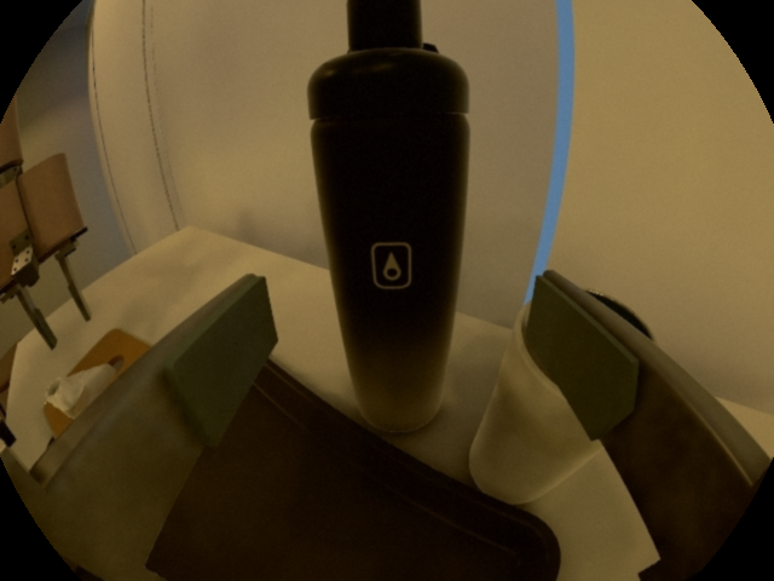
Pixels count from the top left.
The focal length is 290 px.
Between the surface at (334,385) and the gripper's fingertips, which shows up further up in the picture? The gripper's fingertips.
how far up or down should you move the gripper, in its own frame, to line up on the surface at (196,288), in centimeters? 11.4 centimeters down.
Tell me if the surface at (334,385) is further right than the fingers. No.
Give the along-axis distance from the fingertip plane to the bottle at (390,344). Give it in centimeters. 5.4 centimeters.
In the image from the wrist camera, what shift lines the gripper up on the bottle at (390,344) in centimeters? 0.4 centimeters left, then 4.7 centimeters down.
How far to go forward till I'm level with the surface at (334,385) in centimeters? 12.4 centimeters.
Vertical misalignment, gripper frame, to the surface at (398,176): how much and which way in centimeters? 3.5 centimeters up.
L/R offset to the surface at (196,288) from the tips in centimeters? 31.4 centimeters left.
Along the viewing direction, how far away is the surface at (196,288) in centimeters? 39.3 centimeters.
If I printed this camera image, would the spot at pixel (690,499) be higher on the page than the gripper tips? No.
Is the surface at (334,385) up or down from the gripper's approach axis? Down.
